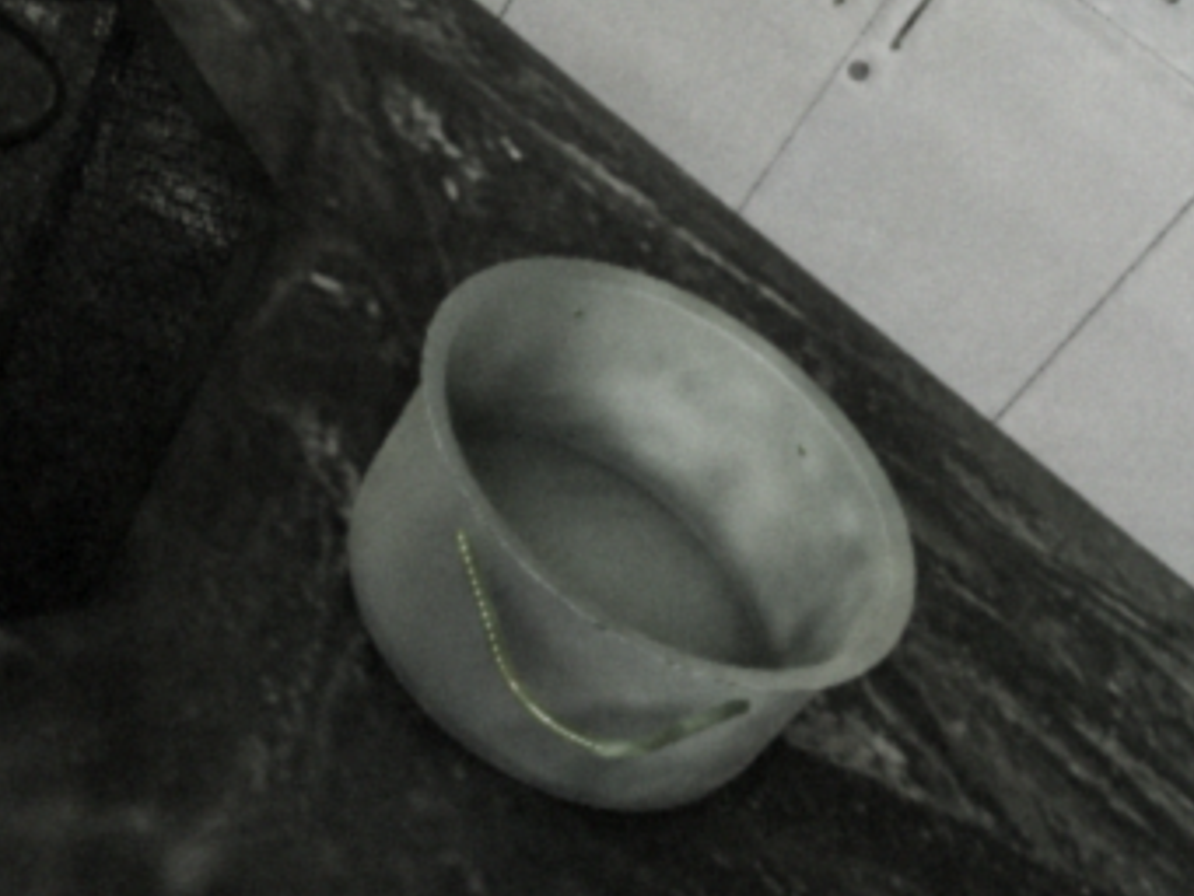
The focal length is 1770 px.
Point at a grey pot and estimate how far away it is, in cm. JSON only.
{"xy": [632, 467], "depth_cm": 45.4}
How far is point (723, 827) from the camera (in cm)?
38.8
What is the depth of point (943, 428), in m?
0.549
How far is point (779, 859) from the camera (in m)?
0.389
